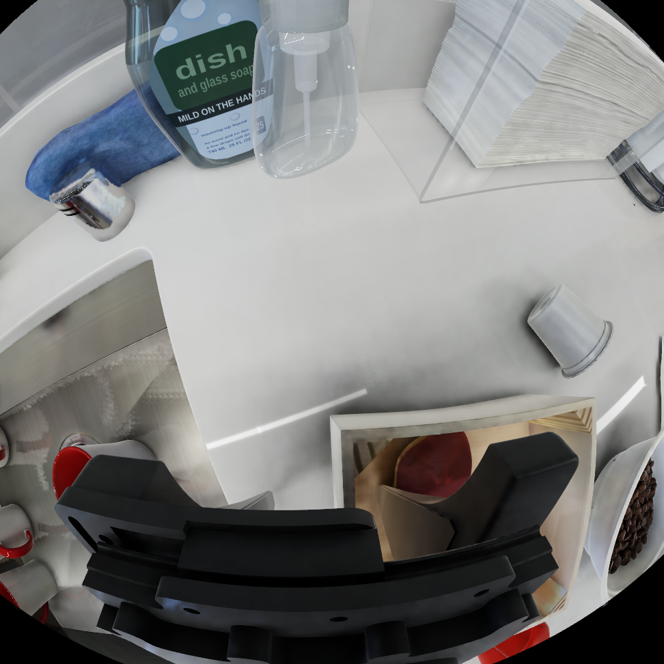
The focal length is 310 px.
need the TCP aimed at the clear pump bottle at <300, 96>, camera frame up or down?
up
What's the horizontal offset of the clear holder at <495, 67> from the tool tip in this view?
right by 7.0 cm
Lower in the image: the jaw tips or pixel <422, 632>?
pixel <422, 632>
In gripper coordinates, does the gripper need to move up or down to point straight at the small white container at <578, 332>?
up
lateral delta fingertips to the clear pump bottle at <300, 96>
left by 1.2 cm
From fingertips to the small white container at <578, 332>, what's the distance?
17.5 cm
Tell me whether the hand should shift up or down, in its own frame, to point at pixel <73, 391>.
down
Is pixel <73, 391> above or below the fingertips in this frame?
above
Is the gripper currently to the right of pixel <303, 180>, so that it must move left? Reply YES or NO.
YES
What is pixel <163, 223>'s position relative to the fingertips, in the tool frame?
left by 11.0 cm, up by 13.9 cm, forward by 9.9 cm
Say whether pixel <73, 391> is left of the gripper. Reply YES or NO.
YES
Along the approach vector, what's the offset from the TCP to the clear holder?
0.5 cm
